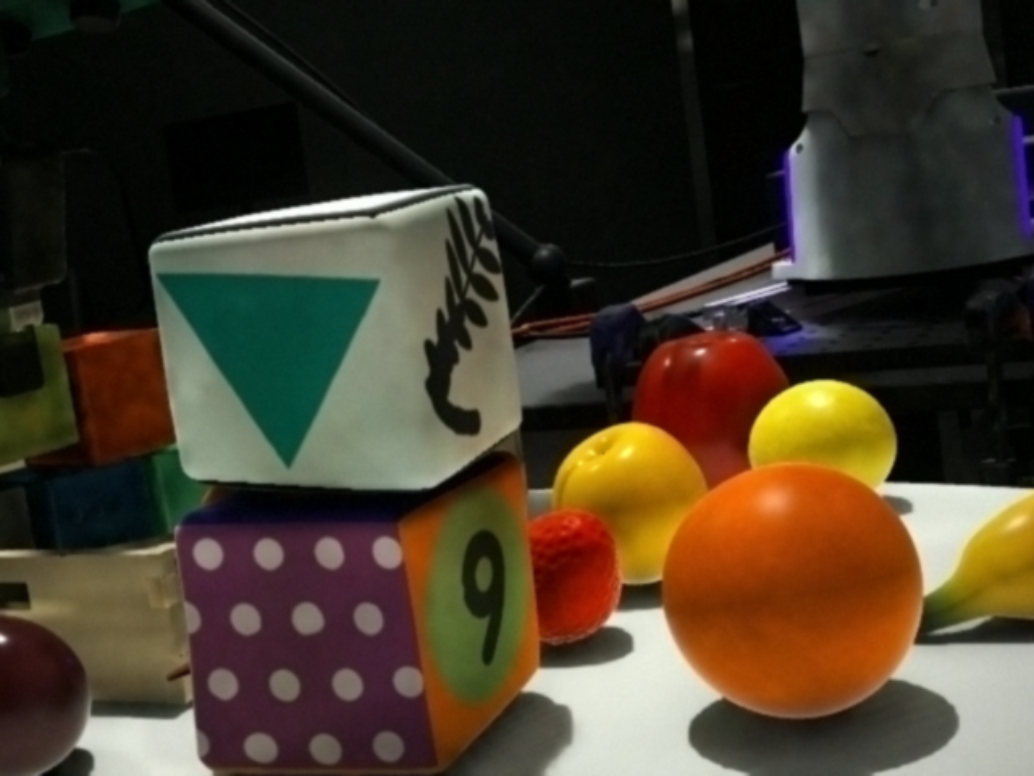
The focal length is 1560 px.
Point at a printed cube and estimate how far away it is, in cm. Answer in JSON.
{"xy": [332, 392], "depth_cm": 41.9}
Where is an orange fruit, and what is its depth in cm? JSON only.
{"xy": [819, 574], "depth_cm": 40.2}
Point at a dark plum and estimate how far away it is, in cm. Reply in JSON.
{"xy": [7, 671], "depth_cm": 46.1}
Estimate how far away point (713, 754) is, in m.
0.42
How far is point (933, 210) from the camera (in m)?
0.94
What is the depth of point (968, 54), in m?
0.95
